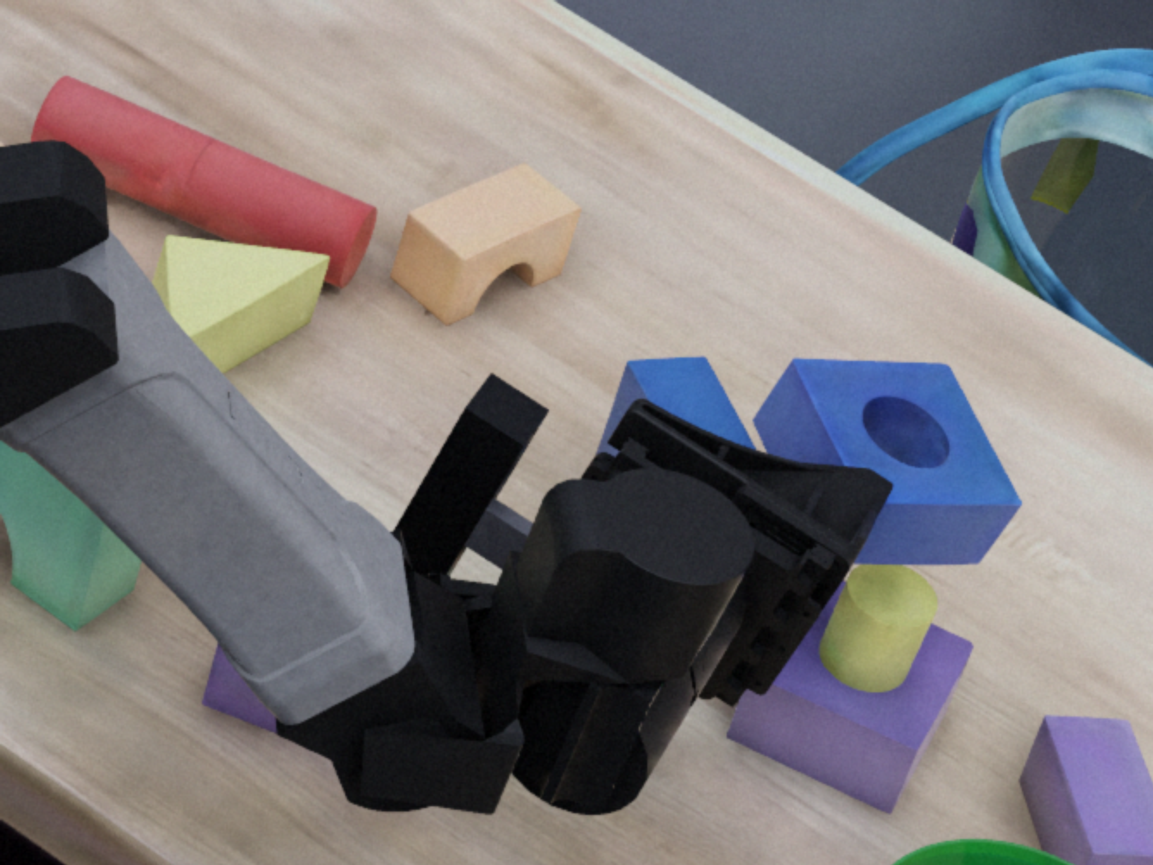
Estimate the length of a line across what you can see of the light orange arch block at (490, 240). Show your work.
Physical size ≈ 8.8 cm
Edges: (396, 283), (574, 202)
Size in the image = √((574 - 396)² + (283 - 202)²) = 196 px
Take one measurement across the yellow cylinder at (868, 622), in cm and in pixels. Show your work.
Physical size ≈ 3.7 cm
Edges: (835, 606), (919, 646)
Size in the image = √((919 - 835)² + (646 - 606)²) = 93 px
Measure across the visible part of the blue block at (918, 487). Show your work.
Physical size ≈ 10.3 cm
Edges: (818, 359), (978, 564)
Size in the image = √((978 - 818)² + (564 - 359)²) = 260 px
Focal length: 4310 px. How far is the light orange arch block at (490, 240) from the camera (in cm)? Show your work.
Depth = focal length · physical size / size in the image = 4310 · 8.8 / 196 = 193.5 cm
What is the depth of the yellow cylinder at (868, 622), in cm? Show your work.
Depth = focal length · physical size / size in the image = 4310 · 3.7 / 93 = 171.5 cm
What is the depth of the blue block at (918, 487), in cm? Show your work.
Depth = focal length · physical size / size in the image = 4310 · 10.3 / 260 = 170.7 cm
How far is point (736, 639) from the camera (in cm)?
158.8
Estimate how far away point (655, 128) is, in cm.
206.1
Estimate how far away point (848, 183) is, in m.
2.07
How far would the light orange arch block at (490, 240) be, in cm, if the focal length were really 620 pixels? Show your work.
Depth = focal length · physical size / size in the image = 620 · 8.8 / 196 = 27.8 cm
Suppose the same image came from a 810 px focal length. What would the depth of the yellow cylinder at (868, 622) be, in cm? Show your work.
Depth = focal length · physical size / size in the image = 810 · 3.7 / 93 = 32.2 cm
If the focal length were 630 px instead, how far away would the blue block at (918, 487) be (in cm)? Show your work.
Depth = focal length · physical size / size in the image = 630 · 10.3 / 260 = 25.0 cm
